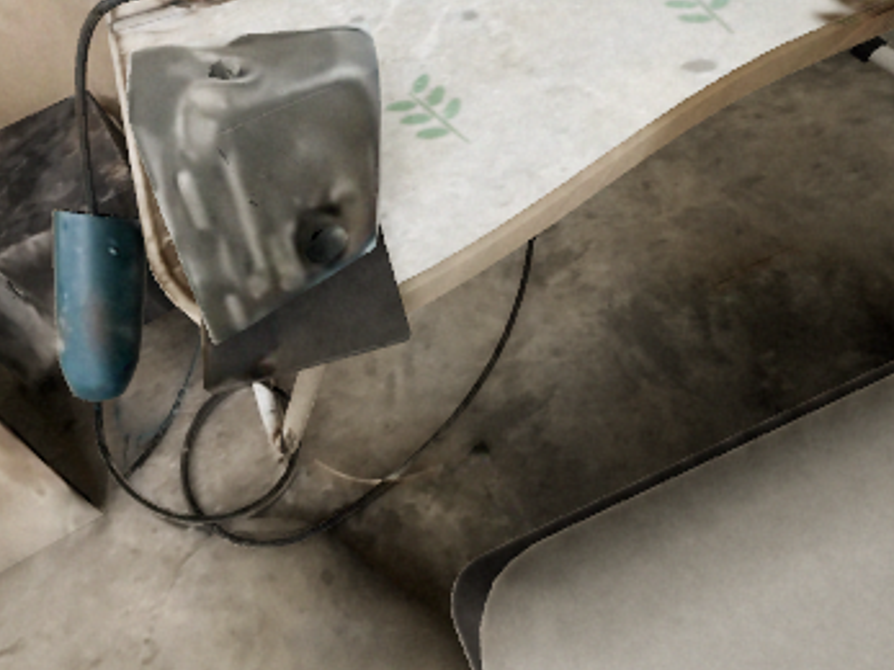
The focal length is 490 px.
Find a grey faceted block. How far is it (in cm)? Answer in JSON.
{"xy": [279, 106], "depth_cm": 11.5}
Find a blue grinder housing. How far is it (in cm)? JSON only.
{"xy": [106, 277], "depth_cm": 31.4}
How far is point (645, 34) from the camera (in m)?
0.201
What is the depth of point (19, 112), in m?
0.440
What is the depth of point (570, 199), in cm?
17.4
